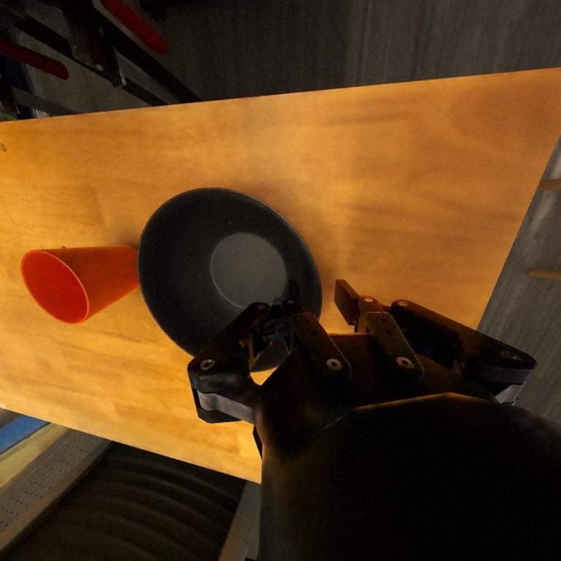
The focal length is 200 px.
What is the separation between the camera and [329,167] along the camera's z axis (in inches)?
7.13

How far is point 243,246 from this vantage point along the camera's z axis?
21.8 centimetres

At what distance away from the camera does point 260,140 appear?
0.185 meters

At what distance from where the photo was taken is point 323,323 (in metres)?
0.237

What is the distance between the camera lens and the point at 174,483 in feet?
1.506

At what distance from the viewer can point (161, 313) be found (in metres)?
0.206

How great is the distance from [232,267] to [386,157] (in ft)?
0.598

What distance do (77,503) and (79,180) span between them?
0.655m

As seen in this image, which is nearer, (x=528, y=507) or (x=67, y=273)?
(x=528, y=507)

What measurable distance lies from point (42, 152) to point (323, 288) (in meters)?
0.372

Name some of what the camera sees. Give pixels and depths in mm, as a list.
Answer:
- orange cup (82,276): 182 mm

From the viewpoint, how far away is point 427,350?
0.106m

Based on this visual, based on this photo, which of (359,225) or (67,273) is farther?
(67,273)

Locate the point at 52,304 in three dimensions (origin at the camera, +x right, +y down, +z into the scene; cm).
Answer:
(-24.2, 2.6, 21.1)

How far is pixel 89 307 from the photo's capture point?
0.189 m

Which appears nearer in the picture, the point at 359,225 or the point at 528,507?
the point at 528,507

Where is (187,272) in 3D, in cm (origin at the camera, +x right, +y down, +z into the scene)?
(-10.7, -0.9, 22.7)

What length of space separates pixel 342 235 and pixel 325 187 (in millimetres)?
48
